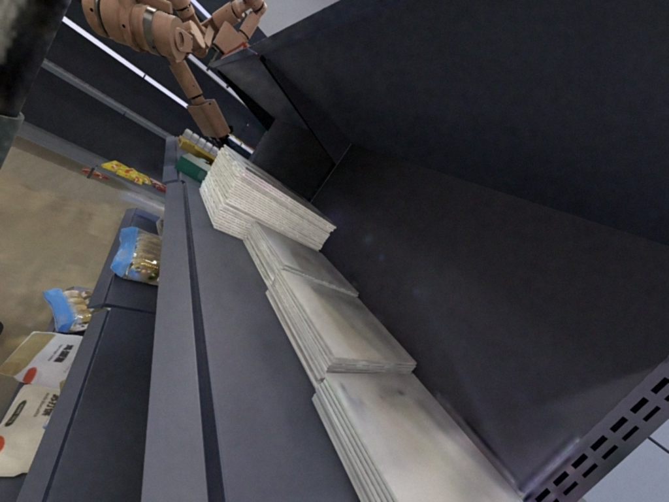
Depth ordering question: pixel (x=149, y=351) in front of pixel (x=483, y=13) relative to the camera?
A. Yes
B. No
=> B. No
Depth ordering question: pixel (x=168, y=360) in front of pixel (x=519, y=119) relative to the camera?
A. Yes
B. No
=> A. Yes
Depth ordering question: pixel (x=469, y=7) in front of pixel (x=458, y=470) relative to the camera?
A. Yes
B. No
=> A. Yes
